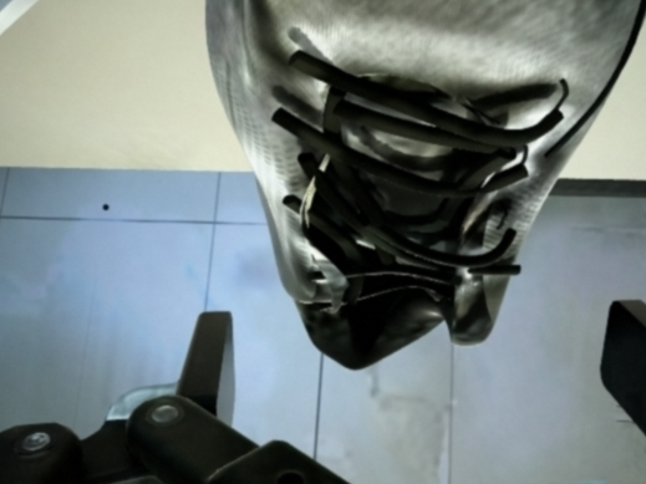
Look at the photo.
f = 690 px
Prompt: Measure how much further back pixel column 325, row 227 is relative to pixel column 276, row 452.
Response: 0.082 m

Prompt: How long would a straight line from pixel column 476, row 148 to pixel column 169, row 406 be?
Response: 0.079 m

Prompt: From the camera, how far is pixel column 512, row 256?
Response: 0.184 m

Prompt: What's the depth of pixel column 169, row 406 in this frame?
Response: 0.111 m

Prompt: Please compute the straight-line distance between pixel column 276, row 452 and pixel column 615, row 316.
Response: 0.096 m

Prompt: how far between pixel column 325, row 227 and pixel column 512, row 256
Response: 0.051 m

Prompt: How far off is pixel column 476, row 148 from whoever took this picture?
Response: 0.142 m

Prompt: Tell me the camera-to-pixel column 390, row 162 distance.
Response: 0.160 m

